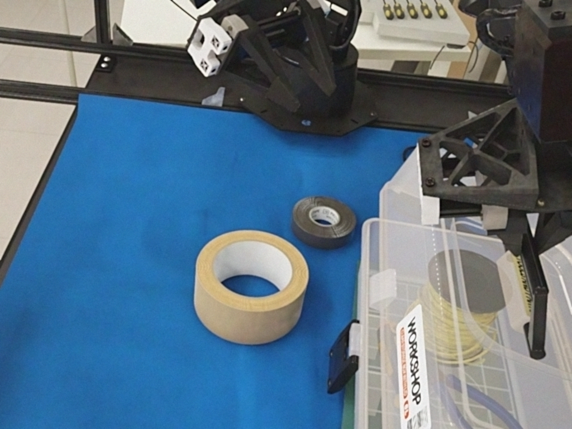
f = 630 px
Let's figure out how wide the beige masking tape roll seen at (219,265) is. 106 mm
In this image, is the electrical tape roll seen at (318,233) narrower than 100 mm? Return a boolean. true
Tell me the distance from the camera to the electrical tape roll seen at (318,233). 715 mm
